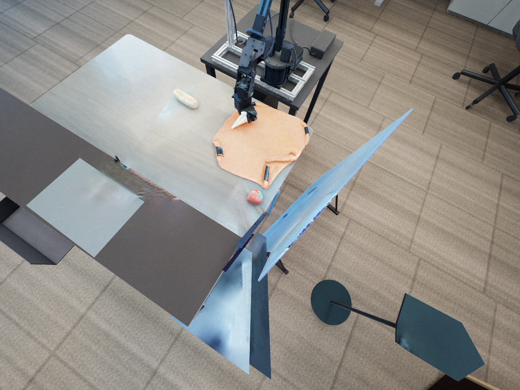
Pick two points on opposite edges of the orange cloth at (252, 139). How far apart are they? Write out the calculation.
Actual size ≈ 26.9 cm
Endpoints: (222, 125), (295, 160)
Apparent size = √((295 - 222)² + (160 - 125)²) = 81 px
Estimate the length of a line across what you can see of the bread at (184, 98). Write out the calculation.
Actual size ≈ 9.3 cm
Endpoints: (173, 91), (197, 106)
Apparent size = √((197 - 173)² + (106 - 91)²) = 28 px
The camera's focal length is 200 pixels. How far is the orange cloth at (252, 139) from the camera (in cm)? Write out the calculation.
Depth = focal length × actual size / apparent size = 200 × 26.9 / 81 = 66.4 cm
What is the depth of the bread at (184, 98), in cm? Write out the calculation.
Depth = focal length × actual size / apparent size = 200 × 9.3 / 28 = 66.4 cm
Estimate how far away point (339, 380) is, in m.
1.076
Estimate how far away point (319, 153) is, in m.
1.560
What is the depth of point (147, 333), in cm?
109.5
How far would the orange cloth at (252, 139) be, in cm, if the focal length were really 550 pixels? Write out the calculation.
Depth = focal length × actual size / apparent size = 550 × 26.9 / 81 = 182.7 cm
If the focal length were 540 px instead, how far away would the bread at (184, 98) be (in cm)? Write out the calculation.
Depth = focal length × actual size / apparent size = 540 × 9.3 / 28 = 179.4 cm
